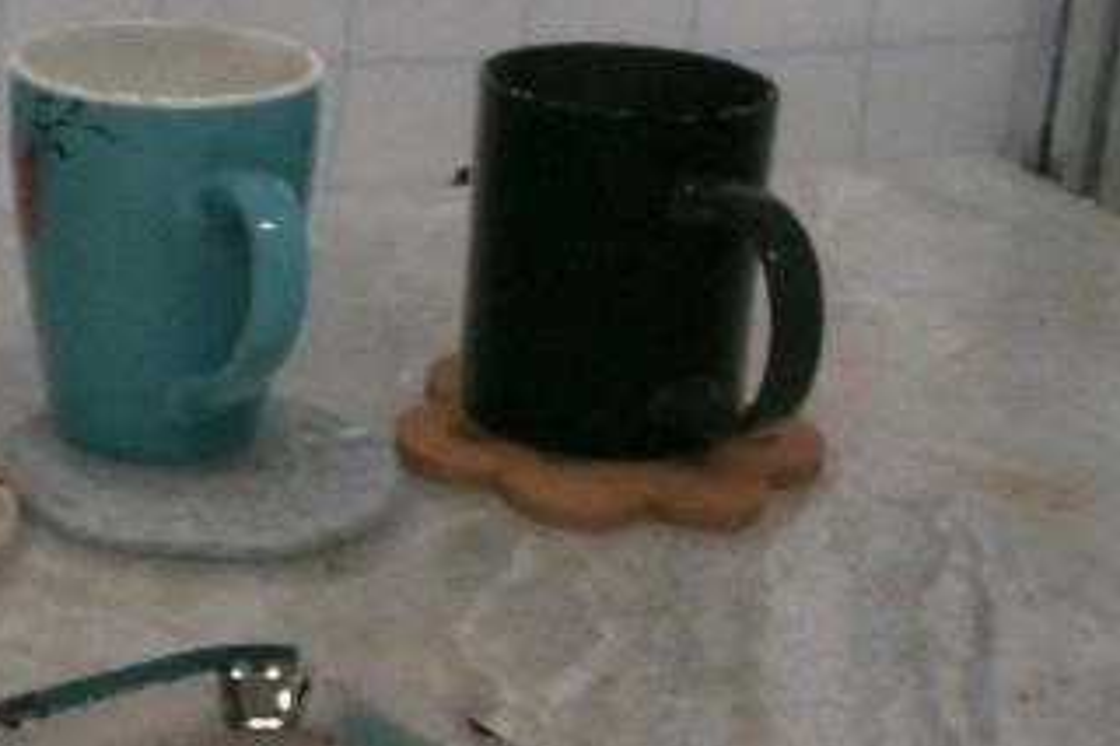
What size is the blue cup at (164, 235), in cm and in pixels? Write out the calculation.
True size ~ 12.4 cm
Edge pixels: (164, 21), (164, 464)
Size in the image = 464 - 21 = 443 px
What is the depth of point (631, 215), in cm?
70.7
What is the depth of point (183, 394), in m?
0.703
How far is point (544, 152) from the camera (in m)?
0.710
